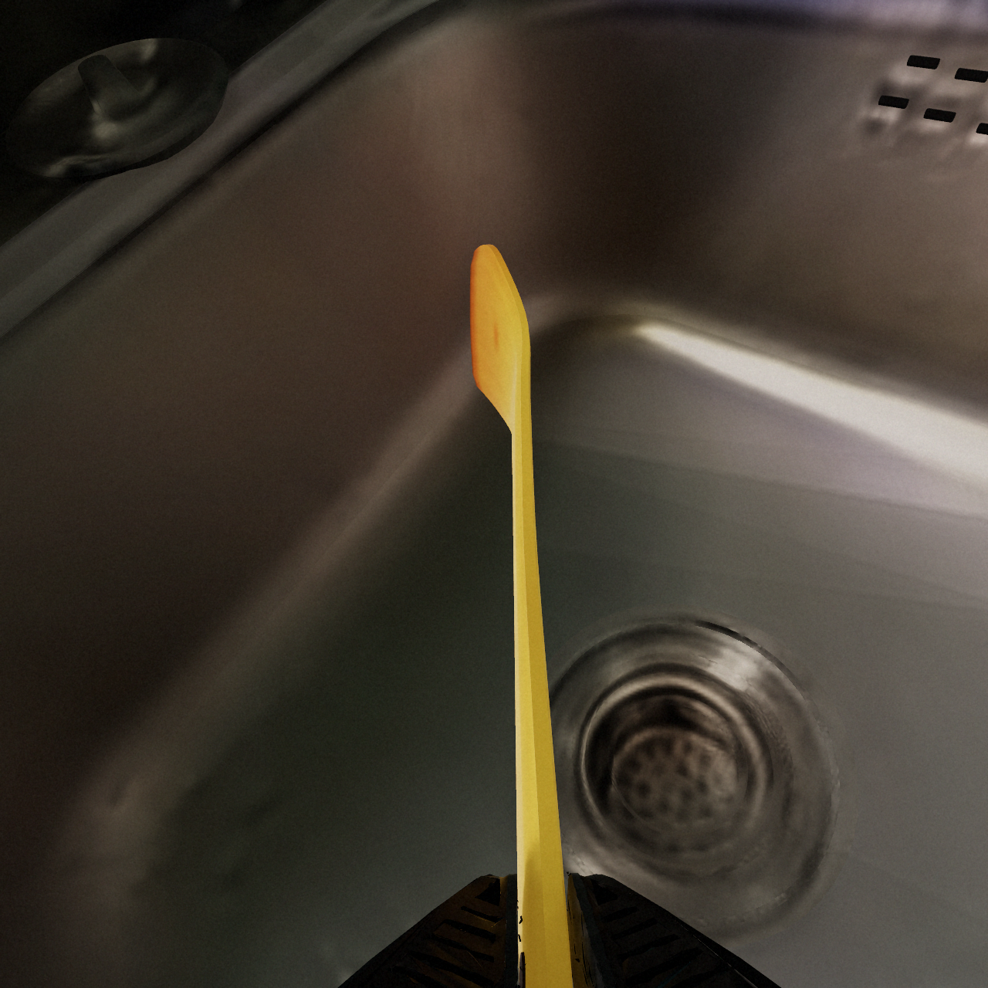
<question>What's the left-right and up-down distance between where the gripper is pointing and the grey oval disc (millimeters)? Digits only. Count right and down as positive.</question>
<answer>[-120, -154]</answer>
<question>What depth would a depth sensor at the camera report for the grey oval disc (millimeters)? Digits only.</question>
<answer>222</answer>
